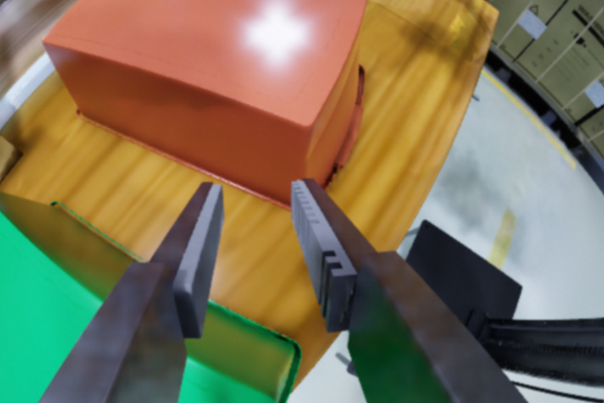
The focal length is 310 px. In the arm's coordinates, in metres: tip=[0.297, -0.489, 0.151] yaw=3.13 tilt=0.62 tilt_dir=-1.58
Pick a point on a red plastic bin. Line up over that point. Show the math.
Red plastic bin: at (245, 88)
Where the gripper would land: (257, 258)
Gap right in the image ~ -0.005 m
Gap up in the image ~ 0.100 m
Image right, in the arm's axes = (cos(yaw), sin(yaw)) = (cos(3.13), sin(3.13)) = (-1.000, 0.012)
Image up, in the arm's axes = (-sin(yaw), cos(yaw)) = (-0.012, -1.000)
Move = gap right * image right + gap up * image up = -0.005 * (-1.000, 0.012) + 0.100 * (-0.012, -1.000) = (0.004, -0.100) m
Goal = tip + move = (0.297, -0.489) + (0.004, -0.100) = (0.301, -0.589) m
Length of the move = sqrt(0.004**2 + (-0.100)**2) = 0.100 m
Lined up before moving (within 0.02 m)? 0.100 >= 0.02, so no
